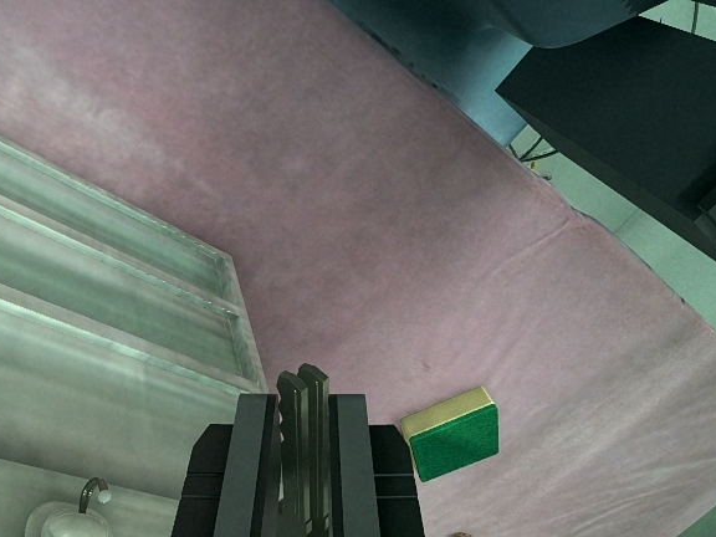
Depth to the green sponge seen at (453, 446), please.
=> About 538 mm.
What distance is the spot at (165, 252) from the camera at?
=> Roughly 337 mm from the viewpoint.
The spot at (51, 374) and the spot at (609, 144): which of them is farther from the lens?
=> I think the spot at (609, 144).
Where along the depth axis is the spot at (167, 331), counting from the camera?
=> The depth is 278 mm.
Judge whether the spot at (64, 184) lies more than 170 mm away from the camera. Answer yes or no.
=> yes
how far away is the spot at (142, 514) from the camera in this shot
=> The camera is 187 mm from the spot at (142, 514).
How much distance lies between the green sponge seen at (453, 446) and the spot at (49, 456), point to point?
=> Roughly 412 mm in a straight line.
